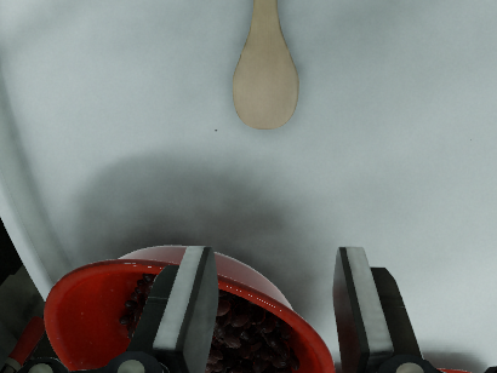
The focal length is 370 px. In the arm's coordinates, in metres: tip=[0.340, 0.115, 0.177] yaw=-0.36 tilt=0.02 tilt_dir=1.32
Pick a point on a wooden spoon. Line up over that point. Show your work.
Wooden spoon: at (267, 74)
Where the gripper would land: (278, 158)
Offset right in the picture ≈ -0.005 m
Offset up in the picture ≈ 0.041 m
Picture right, in the arm's axes = (cos(yaw), sin(yaw)) = (cos(-0.36), sin(-0.36)) = (0.936, -0.352)
Picture up, in the arm's axes = (-sin(yaw), cos(yaw)) = (0.352, 0.936)
Move = offset right × picture right + offset up × picture up = -0.005 × (0.936, -0.352) + 0.041 × (0.352, 0.936) = (0.010, 0.040) m
Goal = tip + move = (0.340, 0.115) + (0.010, 0.040) = (0.350, 0.155) m
Length of the move = √(0.010² + 0.040²) = 0.041 m
Lined up already (within 0.02 m)? 0.041 ≥ 0.02, so no
